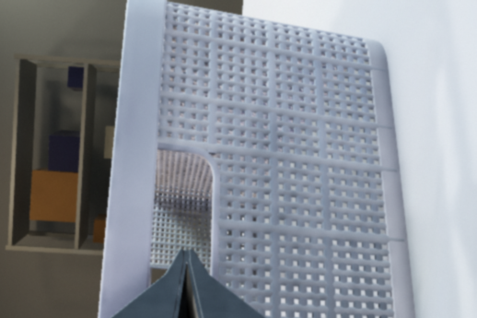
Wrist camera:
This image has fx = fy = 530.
Question: Is the spot at (399, 273) or the spot at (124, 133) nearer my end effector?
Answer: the spot at (124, 133)

Question: Tell me the sideways offset of the spot at (330, 76) relative to the end effector.
Answer: 6.7cm right

Question: In the wrist cam view, is the spot at (330, 76) up or down from where the gripper points, and by how much?
Answer: 7.3cm up

Question: From where this photo was taken, how far away is the spot at (330, 76)?
Answer: 24.7cm

